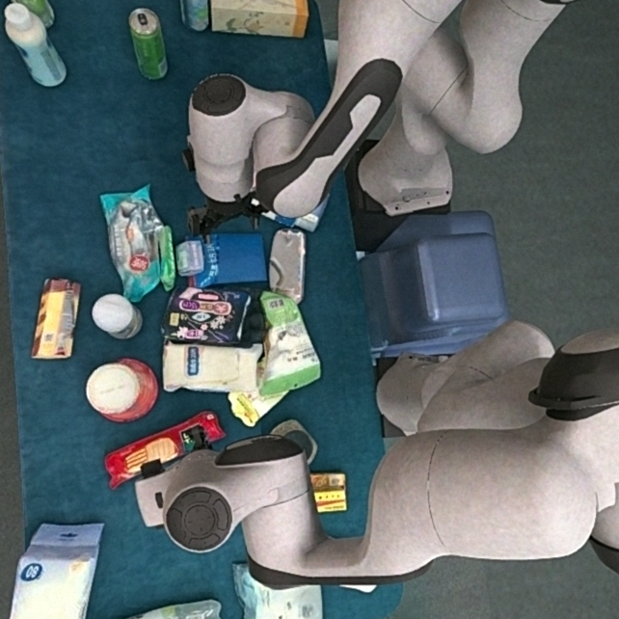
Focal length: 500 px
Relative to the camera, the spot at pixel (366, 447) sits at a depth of one hundred six centimetres.
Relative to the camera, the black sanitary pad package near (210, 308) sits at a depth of one hundred two centimetres.
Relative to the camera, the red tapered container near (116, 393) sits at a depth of ninety centimetres.
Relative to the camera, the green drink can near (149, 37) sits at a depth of one hundred centimetres.
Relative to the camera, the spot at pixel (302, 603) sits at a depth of ninety-six centimetres.
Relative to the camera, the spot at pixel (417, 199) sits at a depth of one hundred fifteen centimetres.
